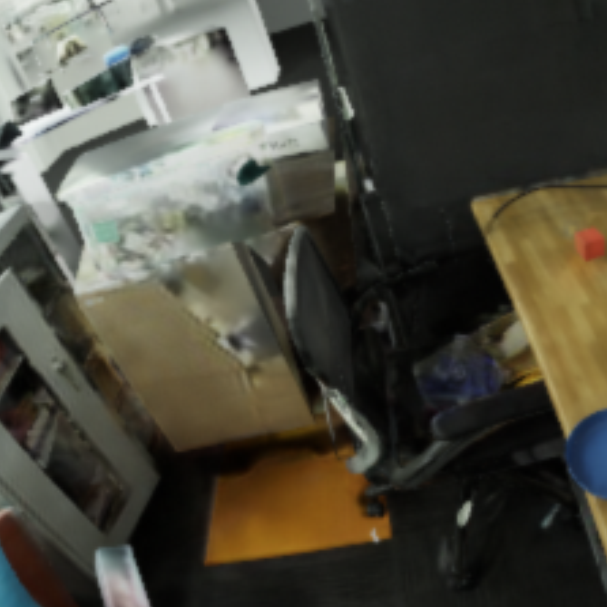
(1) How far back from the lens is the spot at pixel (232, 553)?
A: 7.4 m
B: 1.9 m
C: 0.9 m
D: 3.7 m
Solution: B
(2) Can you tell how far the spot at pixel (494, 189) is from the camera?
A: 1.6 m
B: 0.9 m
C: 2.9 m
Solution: A
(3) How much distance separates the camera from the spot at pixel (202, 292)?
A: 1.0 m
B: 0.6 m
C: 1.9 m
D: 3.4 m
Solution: C
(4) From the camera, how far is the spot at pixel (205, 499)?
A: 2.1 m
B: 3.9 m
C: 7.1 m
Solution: A
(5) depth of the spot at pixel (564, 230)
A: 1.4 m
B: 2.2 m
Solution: A
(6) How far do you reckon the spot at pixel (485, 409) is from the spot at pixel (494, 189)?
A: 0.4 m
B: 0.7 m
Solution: B
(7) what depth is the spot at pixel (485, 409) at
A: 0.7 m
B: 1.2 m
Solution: B
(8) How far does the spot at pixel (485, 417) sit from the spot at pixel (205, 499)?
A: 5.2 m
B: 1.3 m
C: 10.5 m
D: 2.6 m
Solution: B
